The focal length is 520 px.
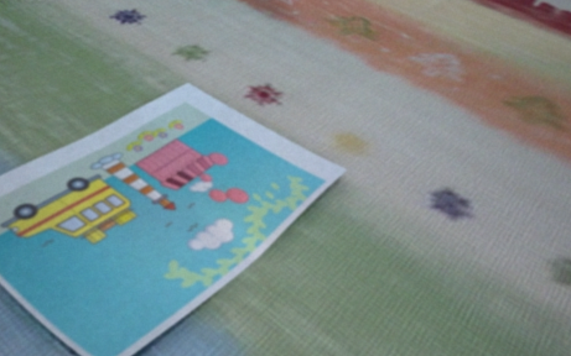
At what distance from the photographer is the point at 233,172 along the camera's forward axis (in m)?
0.25

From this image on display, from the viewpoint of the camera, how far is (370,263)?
0.23 metres

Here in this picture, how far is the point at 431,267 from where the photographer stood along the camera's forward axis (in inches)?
9.14

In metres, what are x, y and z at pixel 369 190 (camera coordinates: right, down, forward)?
(0.041, 0.006, 0.262)

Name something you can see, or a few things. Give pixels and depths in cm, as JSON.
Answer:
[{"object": "cartoon picture sheet", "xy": [84, 260], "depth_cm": 19.1}]

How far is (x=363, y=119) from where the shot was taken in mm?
309

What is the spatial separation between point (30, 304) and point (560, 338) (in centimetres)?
20.2

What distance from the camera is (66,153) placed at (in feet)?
0.77

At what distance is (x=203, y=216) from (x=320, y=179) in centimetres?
5.9

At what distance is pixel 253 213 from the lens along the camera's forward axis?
230 mm

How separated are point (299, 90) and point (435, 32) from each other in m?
0.16

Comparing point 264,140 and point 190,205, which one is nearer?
point 190,205

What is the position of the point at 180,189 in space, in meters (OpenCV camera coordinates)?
(-0.048, 0.005, 0.234)

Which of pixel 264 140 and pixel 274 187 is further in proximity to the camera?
pixel 264 140

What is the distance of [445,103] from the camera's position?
34.1cm

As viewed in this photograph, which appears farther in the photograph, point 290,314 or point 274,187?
point 274,187

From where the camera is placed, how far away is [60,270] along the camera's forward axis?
185 mm

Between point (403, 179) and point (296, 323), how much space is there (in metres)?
0.11
